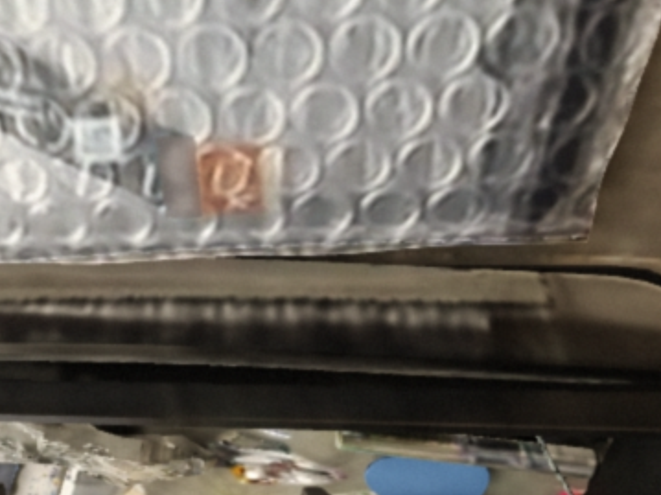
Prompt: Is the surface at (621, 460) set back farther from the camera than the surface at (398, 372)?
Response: Yes

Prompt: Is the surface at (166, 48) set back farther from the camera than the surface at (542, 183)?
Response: No

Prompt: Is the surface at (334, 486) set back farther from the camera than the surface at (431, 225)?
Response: Yes

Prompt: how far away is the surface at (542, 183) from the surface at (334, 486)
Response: 3.9 inches

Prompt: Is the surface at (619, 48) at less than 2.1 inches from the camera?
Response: No

